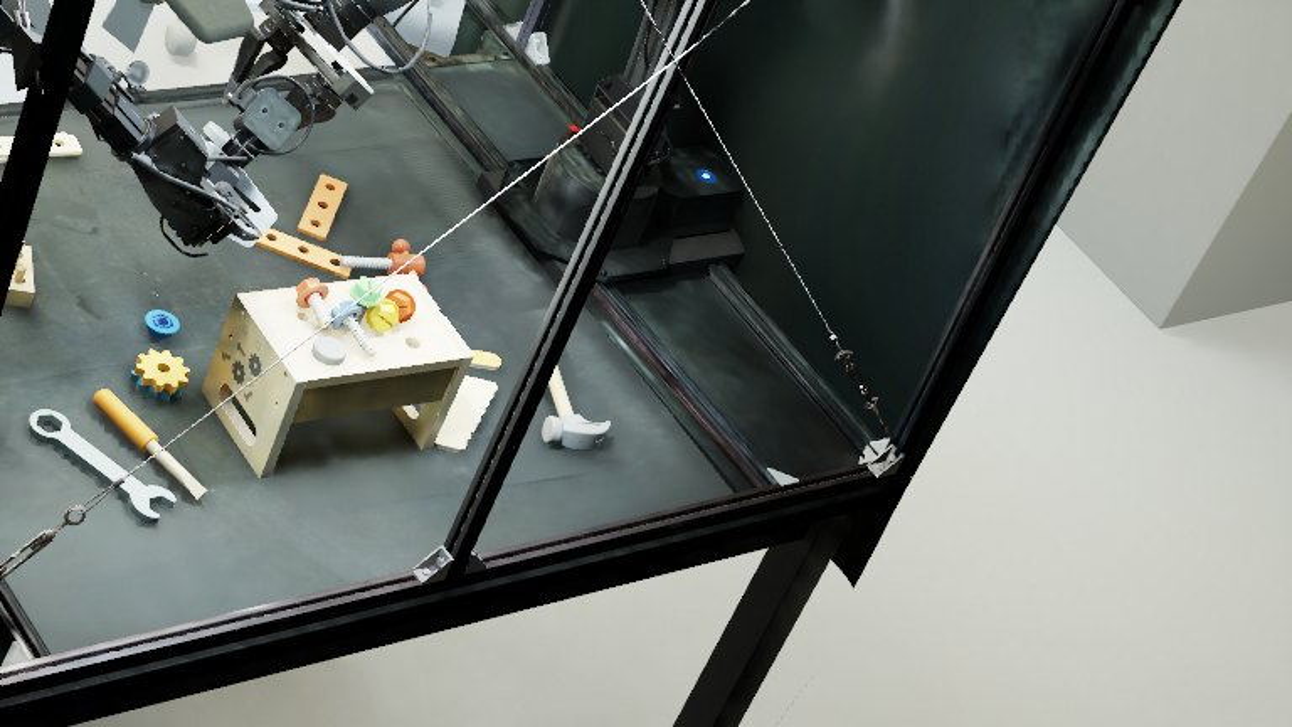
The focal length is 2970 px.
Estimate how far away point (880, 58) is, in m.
3.205
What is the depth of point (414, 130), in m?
3.379
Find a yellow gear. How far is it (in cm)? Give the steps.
Position in the image: (162, 381)
Edge pixels: (136, 365), (188, 376)
Span in the image = √((188 − 136)² + (376 − 365)²) = 53 px
True span ≈ 5.1 cm
Depth = focal length × true span / span in the image = 2970 × 5.1 / 53 = 285.8 cm
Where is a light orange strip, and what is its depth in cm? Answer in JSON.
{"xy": [312, 209], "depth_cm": 318.4}
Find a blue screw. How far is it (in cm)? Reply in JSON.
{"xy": [354, 310], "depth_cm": 282.7}
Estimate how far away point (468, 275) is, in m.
3.207
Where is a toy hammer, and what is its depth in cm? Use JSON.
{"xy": [569, 436], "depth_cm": 302.9}
